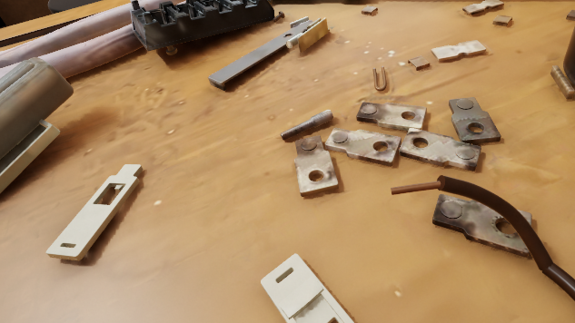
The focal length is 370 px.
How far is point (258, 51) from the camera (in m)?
0.194
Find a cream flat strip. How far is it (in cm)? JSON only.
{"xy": [89, 226], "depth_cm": 11.9}
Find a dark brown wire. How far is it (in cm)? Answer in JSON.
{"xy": [547, 268], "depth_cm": 8.7}
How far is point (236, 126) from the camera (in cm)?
15.5
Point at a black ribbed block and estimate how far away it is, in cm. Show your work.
Pixel: (189, 20)
Opposite edges: (132, 30), (271, 5)
Size in pixels = √((271 − 132)² + (30 − 5)²) = 141 px
Actual size ≈ 8.3 cm
Distance = focal length × actual size / size in pixels = 370 × 8.3 / 141 = 21.8 cm
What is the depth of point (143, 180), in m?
0.139
